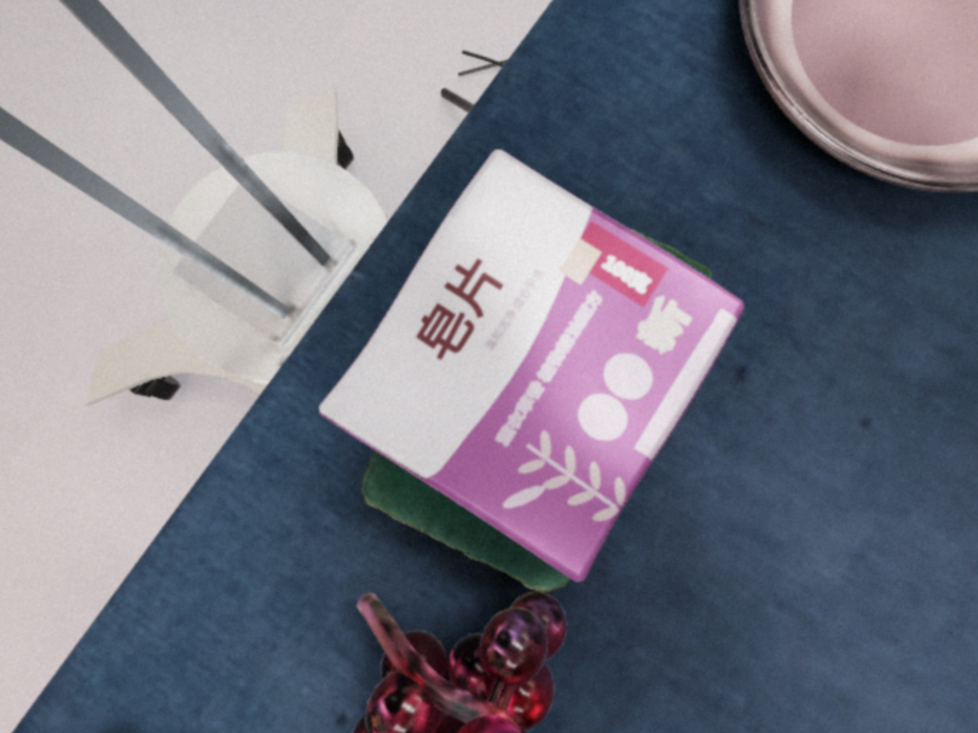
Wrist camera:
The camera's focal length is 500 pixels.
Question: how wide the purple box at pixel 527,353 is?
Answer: 2.5 inches

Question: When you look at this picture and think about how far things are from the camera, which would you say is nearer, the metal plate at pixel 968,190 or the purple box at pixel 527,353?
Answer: The purple box

